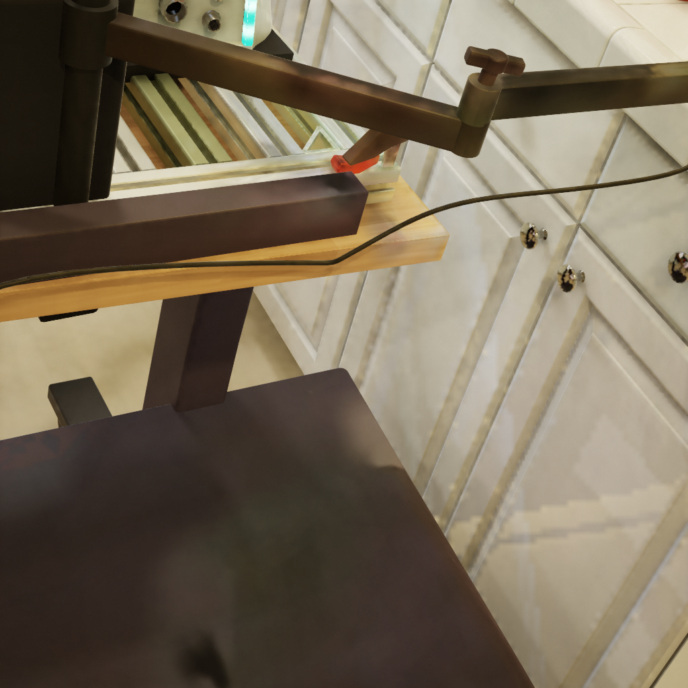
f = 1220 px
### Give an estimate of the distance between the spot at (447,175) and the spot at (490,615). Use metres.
0.54

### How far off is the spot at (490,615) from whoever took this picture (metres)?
1.37

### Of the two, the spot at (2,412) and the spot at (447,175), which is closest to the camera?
spot at (447,175)

